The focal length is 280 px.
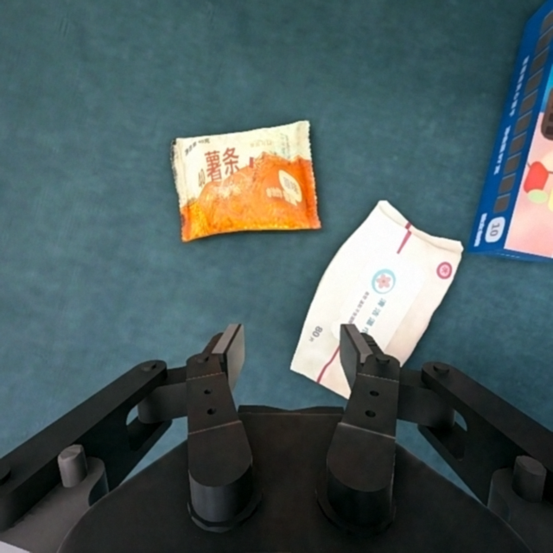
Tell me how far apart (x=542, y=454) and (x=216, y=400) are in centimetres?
7.7

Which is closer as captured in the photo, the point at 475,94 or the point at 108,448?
the point at 108,448

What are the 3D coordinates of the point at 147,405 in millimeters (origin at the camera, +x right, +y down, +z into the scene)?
(-46, 46, 101)

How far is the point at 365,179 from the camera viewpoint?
27.3 cm

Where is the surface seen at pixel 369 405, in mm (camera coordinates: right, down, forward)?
(24, 33, 73)

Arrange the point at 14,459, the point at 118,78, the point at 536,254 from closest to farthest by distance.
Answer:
the point at 14,459 < the point at 536,254 < the point at 118,78

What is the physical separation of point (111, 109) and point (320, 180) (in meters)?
0.224

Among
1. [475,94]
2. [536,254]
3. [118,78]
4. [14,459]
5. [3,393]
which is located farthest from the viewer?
[3,393]

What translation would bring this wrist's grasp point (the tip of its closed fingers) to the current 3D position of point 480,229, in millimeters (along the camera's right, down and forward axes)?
(177, -78, 105)

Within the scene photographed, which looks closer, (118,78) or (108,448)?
(108,448)

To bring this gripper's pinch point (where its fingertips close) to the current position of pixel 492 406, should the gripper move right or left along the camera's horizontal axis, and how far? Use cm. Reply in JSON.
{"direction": "right", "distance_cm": 5.2}

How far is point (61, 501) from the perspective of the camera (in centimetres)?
6.3

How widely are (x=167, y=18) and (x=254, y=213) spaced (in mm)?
216

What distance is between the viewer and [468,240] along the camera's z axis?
26.9cm

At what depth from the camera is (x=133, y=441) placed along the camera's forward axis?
95 millimetres

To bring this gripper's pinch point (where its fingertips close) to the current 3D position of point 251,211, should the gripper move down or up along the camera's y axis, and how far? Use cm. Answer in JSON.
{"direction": "up", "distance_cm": 9.5}

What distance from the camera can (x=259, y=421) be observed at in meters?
0.077

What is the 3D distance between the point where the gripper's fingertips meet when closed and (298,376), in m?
0.152

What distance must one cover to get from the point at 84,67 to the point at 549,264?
0.494 metres

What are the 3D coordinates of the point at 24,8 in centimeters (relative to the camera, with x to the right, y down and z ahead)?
(-25.6, -27.3, 28.7)

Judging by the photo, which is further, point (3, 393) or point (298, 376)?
point (3, 393)

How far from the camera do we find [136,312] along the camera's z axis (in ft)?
0.968

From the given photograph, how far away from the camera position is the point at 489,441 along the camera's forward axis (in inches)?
2.89

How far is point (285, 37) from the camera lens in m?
0.272

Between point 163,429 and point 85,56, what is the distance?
1.198 ft

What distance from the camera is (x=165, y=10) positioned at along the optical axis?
27.8cm

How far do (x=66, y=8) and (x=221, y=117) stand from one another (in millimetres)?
194
